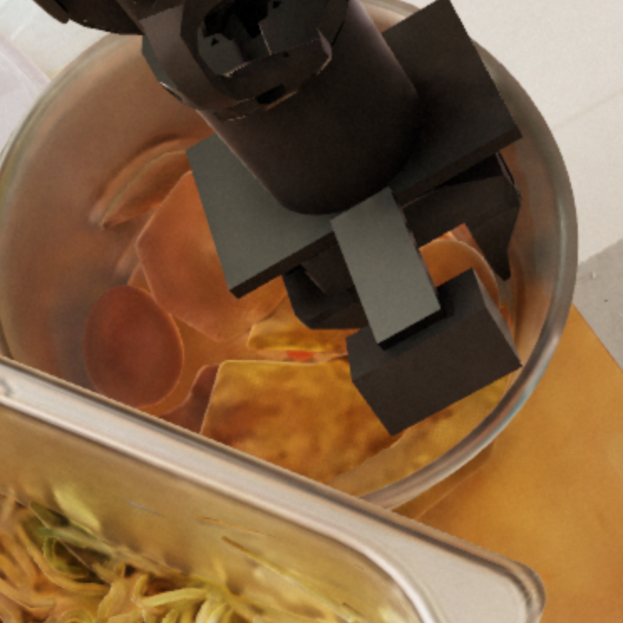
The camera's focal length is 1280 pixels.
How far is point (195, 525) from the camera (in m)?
0.389
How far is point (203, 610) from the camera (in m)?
0.442
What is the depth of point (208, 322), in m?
0.477
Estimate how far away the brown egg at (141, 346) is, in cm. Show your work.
Physical size: about 3.7 cm
Edge pixels: (82, 346), (182, 346)
Size in pixels = 182 - 82 = 100 px
Distance from the camera = focal length * physical size / size in pixels = 1280 * 3.7 / 100 = 47.4 cm
